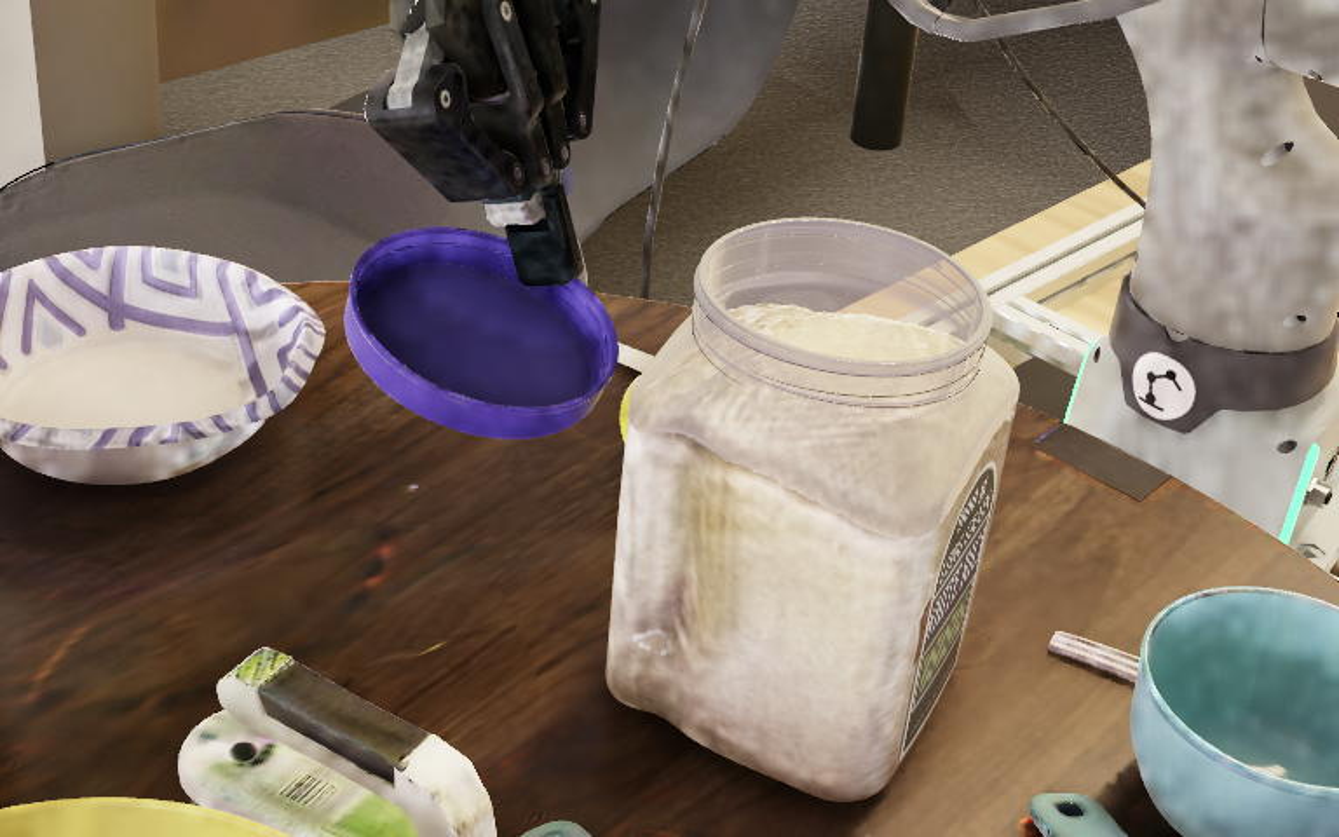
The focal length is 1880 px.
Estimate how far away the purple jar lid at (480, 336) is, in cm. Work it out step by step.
Real span ≈ 9.5 cm
Edges: (355, 266), (597, 402)
Span in the image = √((597 - 355)² + (402 - 266)²) = 278 px
Distance from the camera = focal length · real span / span in the image = 1880 · 9.5 / 278 = 64.2 cm
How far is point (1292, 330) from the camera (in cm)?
97.8
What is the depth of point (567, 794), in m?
0.583
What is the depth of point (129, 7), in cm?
224.9
